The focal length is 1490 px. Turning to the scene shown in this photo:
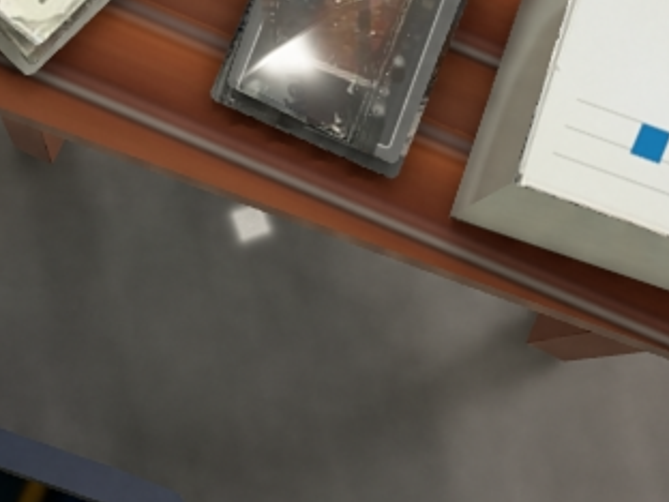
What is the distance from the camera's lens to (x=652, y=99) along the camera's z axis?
588 millimetres

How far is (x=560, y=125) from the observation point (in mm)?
582

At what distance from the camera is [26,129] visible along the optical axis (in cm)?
106.6

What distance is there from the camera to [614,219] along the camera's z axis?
0.583 meters

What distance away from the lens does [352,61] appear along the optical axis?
64.0 centimetres

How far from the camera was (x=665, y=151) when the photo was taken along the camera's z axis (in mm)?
587

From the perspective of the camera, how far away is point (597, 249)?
0.638 meters

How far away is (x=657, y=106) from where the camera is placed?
0.588 metres

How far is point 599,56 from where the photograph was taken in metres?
0.587
